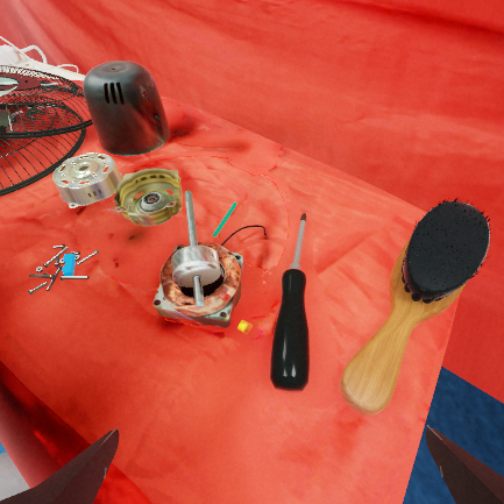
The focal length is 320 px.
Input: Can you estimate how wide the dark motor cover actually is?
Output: 10.1 cm.
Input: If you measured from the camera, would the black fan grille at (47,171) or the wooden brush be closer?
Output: The wooden brush.
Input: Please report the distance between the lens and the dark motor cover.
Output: 44.2 cm.
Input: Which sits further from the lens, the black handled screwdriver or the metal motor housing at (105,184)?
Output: The metal motor housing.
